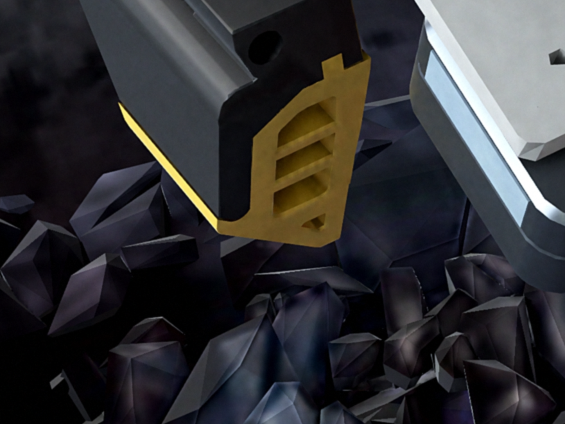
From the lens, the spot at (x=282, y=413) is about 60.9 centimetres away.
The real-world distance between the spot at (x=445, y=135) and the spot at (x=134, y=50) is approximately 7.5 centimetres.
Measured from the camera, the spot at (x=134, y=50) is 48.7 centimetres away.
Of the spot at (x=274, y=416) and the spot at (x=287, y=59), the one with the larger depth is the spot at (x=274, y=416).
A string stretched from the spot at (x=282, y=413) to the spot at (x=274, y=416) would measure 0.2 centimetres.
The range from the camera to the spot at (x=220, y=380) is 62.6 centimetres.
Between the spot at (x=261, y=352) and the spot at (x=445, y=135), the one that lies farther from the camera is the spot at (x=261, y=352).
